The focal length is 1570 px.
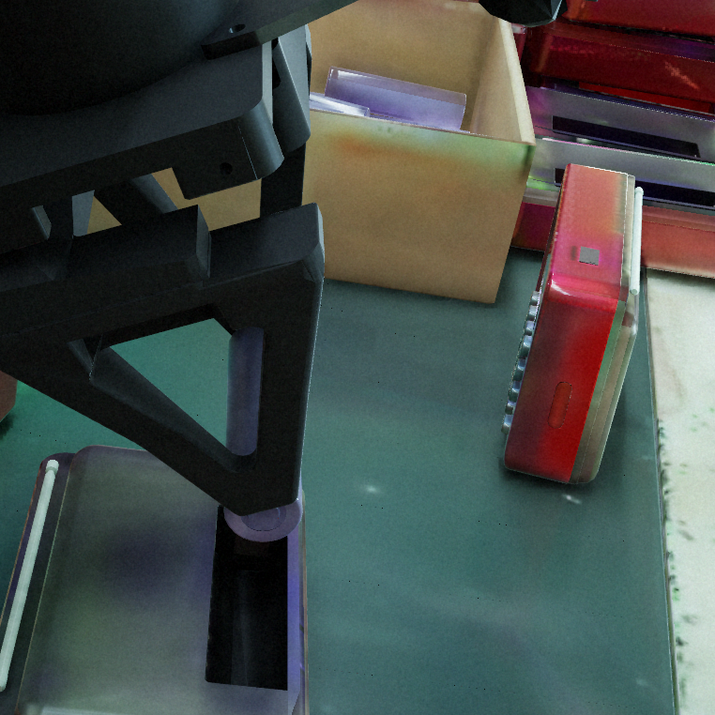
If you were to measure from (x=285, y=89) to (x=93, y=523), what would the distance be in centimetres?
12.9

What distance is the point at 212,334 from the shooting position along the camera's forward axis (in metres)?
0.56

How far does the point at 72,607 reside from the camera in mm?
356

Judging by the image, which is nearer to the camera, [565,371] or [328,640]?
[328,640]

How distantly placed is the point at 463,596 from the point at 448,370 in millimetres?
132

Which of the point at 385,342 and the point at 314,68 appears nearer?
the point at 385,342

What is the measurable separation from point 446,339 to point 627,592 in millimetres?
154

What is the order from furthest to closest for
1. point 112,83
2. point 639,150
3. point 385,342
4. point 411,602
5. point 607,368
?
1. point 639,150
2. point 385,342
3. point 607,368
4. point 411,602
5. point 112,83

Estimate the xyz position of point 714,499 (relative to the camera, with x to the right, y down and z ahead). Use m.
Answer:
(0.116, 0.046, 0.509)

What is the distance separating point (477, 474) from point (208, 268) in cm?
22.6

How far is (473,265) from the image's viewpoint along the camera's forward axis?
1.998 ft

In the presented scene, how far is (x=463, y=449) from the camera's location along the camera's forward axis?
51.6 cm

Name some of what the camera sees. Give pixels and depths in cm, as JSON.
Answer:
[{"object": "radio", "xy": [574, 307], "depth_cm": 47.3}]

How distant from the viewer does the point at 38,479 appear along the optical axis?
16.11 inches

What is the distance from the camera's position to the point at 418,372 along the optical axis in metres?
0.56

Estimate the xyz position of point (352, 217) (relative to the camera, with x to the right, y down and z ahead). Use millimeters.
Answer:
(-2, -54, 600)

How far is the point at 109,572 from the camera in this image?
37.0cm

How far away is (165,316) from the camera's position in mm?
305
